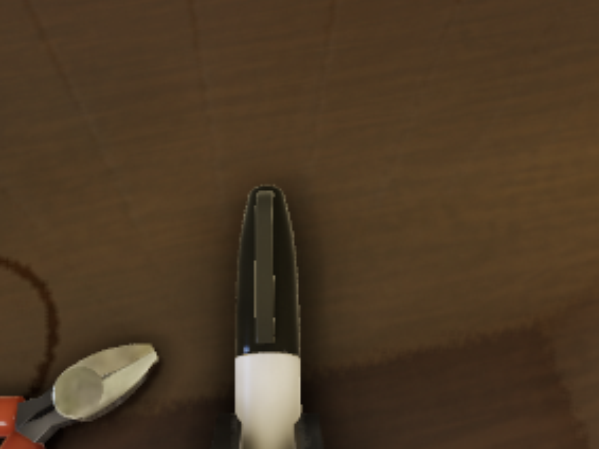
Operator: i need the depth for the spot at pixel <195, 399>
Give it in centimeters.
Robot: That's 18 cm.
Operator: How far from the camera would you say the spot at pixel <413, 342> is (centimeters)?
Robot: It's 19 cm away.
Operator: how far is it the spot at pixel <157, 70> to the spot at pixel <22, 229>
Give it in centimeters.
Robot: Roughly 8 cm in a straight line.
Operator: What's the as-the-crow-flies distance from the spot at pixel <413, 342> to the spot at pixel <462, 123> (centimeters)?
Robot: I'd say 8 cm.
